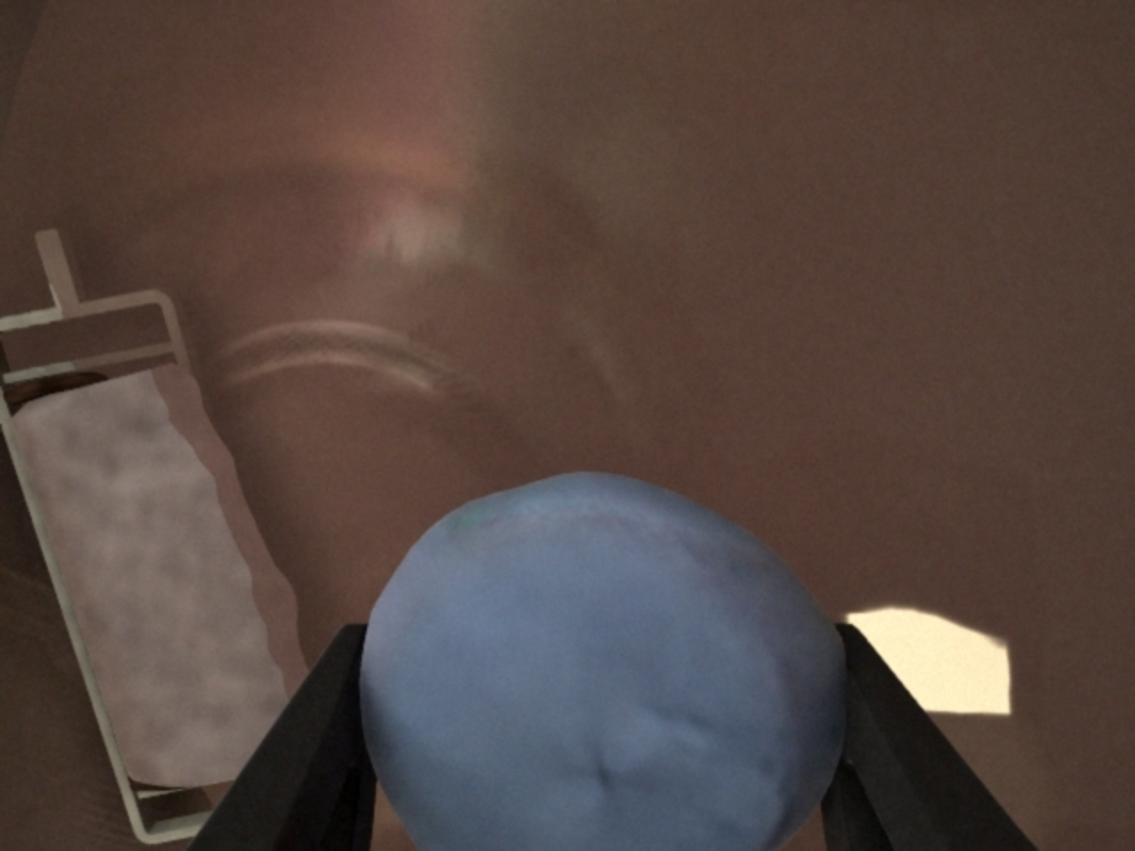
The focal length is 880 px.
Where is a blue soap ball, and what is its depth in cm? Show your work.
Location: (577, 628)
Opposite edges: (361, 661), (845, 661)
Size in pixels = 845 - 361 = 484 px
Physical size ≈ 5.2 cm
Depth = focal length × physical size / size in pixels = 880 × 5.2 / 484 = 9.5 cm
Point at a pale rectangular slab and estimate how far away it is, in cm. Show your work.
Location: (121, 468)
Opposite edges: (84, 372), (218, 781)
Size in pixels = √((218 - 84)² + (781 - 372)²) = 430 px
Physical size ≈ 7.1 cm
Depth = focal length × physical size / size in pixels = 880 × 7.1 / 430 = 14.5 cm
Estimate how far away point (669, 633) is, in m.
0.087
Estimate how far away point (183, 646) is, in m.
0.144
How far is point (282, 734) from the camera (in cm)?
8.5
